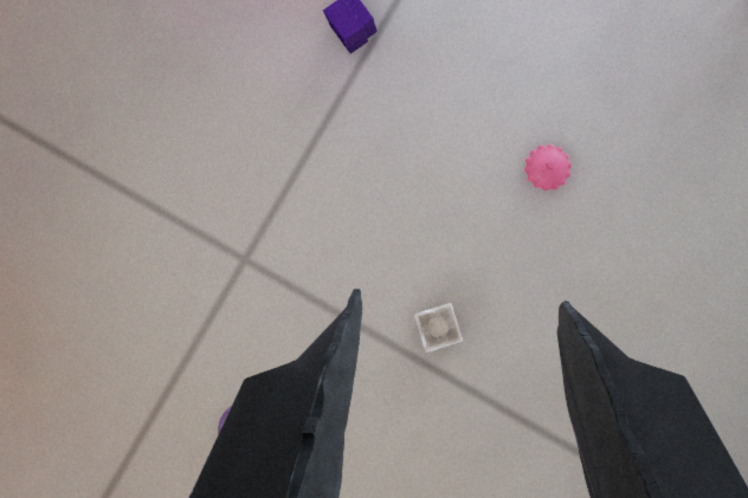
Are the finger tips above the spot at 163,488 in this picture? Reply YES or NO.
YES
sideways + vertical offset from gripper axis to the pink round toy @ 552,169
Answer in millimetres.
right 58 millimetres and down 36 millimetres
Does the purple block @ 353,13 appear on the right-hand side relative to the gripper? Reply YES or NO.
NO
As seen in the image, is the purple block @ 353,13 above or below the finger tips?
above
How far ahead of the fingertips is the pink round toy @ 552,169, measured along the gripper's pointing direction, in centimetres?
21.1 centimetres
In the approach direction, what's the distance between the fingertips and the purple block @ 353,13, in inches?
9.4 inches
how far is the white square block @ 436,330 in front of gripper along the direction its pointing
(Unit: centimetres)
16.9 centimetres
